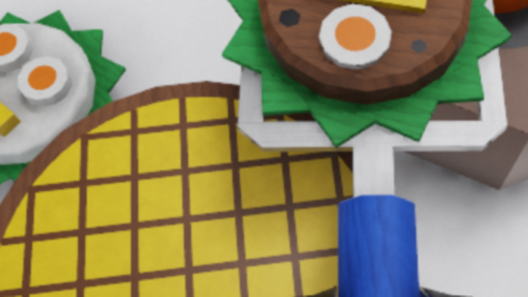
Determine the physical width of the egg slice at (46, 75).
around 2.4 centimetres
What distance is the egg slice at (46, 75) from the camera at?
around 36.6 centimetres
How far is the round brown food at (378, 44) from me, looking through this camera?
around 25.0 centimetres
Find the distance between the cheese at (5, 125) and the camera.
around 35.5 centimetres
